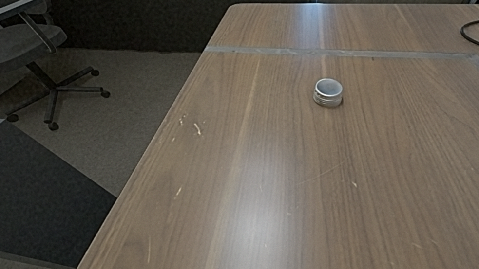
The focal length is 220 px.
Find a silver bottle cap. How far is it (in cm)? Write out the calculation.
Location: (331, 88)
Edge pixels: (313, 90), (342, 95)
Size in pixels = √((342 - 313)² + (95 - 90)²) = 29 px
Actual size ≈ 3.7 cm
Depth = focal length · actual size / size in pixels = 220 · 3.7 / 29 = 28.1 cm
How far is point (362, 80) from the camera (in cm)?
33.0
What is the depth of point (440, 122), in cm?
27.1
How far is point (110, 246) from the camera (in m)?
0.19
